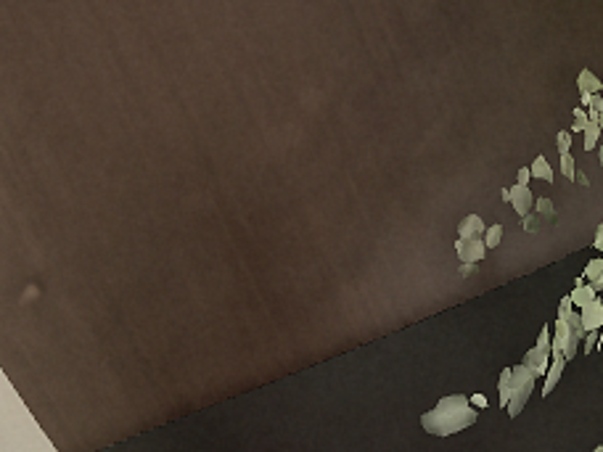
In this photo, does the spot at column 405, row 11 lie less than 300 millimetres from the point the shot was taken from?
yes
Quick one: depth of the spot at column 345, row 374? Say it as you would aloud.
one hundred eighty-two millimetres
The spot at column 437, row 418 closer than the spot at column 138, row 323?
yes
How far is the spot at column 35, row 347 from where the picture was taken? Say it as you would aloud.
one hundred seventy-nine millimetres
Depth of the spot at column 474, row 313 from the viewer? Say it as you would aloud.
one hundred seventy-nine millimetres
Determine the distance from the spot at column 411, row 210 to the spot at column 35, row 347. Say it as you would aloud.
one hundred fourteen millimetres
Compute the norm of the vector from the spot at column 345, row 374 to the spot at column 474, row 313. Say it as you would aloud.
forty millimetres
